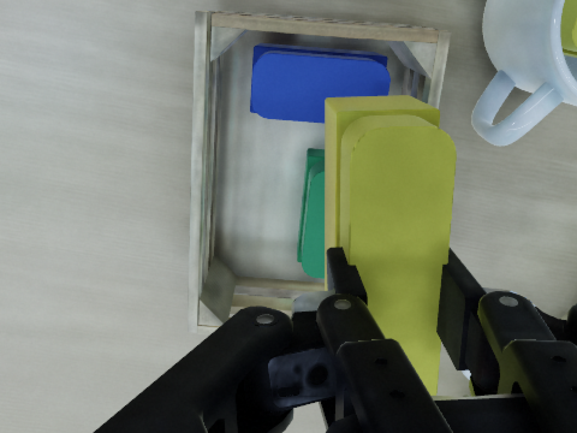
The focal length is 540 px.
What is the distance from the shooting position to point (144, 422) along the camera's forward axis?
8.8 centimetres

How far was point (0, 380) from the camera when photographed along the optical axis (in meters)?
0.37

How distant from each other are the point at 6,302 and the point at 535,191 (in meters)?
0.34

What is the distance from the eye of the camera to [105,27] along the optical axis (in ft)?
0.94

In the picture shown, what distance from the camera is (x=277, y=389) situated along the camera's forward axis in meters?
0.12

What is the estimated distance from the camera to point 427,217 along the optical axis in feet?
0.49

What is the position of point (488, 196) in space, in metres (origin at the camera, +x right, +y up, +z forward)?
(0.117, 0.012, 0.319)

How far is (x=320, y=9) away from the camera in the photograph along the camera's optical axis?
284 mm

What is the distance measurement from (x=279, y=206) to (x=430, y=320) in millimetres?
169

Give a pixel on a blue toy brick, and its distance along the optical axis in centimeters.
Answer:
(301, 84), 23.5 centimeters

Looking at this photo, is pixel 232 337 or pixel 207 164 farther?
pixel 207 164

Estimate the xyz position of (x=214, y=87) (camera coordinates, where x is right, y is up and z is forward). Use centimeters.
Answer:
(-3.7, 6.4, 26.8)

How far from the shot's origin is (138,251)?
0.33 m

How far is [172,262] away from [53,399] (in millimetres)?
139

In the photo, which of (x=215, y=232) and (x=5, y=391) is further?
(x=5, y=391)

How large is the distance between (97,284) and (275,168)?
0.451 feet

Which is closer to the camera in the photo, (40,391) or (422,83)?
(422,83)

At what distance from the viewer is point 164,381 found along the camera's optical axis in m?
0.10
